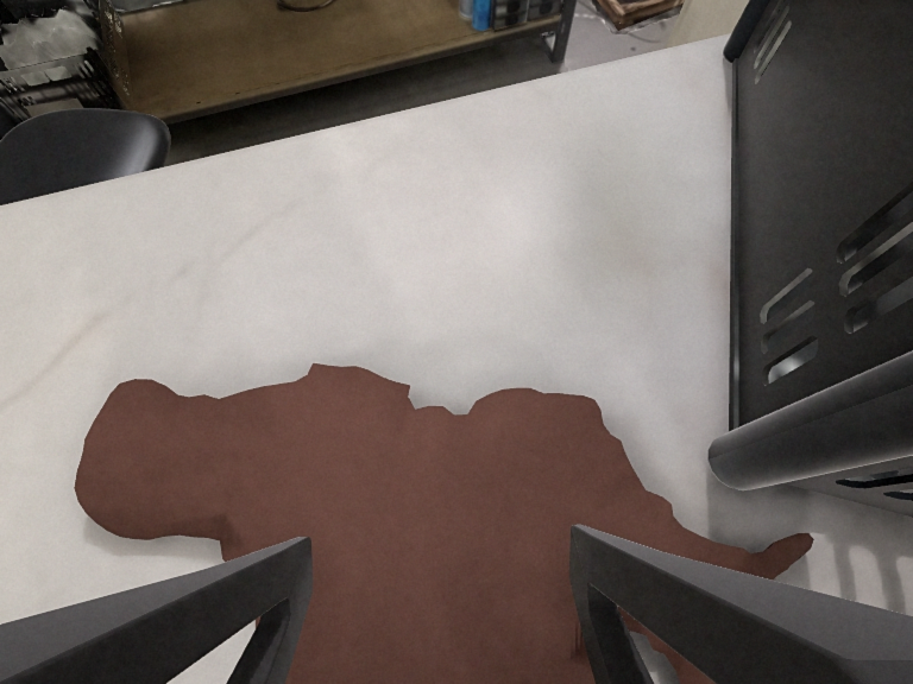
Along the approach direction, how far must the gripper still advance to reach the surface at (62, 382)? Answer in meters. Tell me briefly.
0.085 m ahead.
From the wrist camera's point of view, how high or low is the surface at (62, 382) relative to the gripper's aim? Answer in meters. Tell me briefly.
Move 0.025 m up.
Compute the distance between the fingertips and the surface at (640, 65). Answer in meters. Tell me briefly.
I'd put it at 0.310 m.
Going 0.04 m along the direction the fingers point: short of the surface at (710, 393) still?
yes
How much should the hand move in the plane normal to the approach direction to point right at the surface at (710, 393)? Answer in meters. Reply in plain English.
0.111 m right and 0.020 m up to line up with the surface at (710, 393).
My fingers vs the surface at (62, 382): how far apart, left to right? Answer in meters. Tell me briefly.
Around 0.163 m left.
